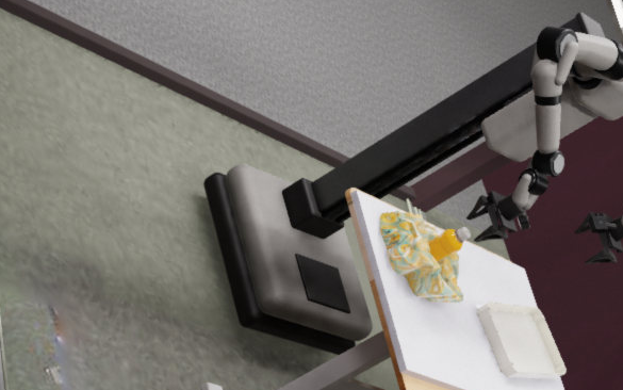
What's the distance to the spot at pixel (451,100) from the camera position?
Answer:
473 cm
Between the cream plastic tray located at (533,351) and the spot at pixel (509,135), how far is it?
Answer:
58 cm
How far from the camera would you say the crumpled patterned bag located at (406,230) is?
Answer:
424 cm
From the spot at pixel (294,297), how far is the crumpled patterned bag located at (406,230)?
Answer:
62 cm
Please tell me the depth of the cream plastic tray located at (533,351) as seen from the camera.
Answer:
462 cm
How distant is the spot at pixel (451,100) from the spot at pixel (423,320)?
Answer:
77 cm
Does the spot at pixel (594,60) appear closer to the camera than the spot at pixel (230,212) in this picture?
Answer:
Yes
